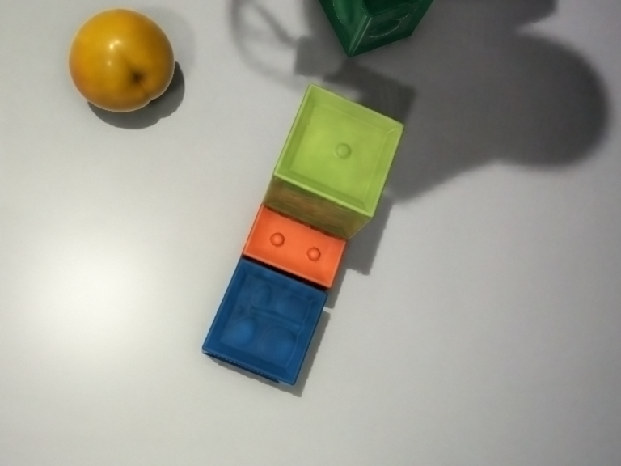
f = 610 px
The distance between the lens and the yellow green block located at x=320, y=162 is 30.3cm.
The distance from the camera to the blue block located at x=280, y=311 is 33.7cm.
From the viewpoint of this photo, the yellow sphere located at x=125, y=61 is 34.9cm away.
Looking through the camera, point x=123, y=154 is about 39.2cm away.
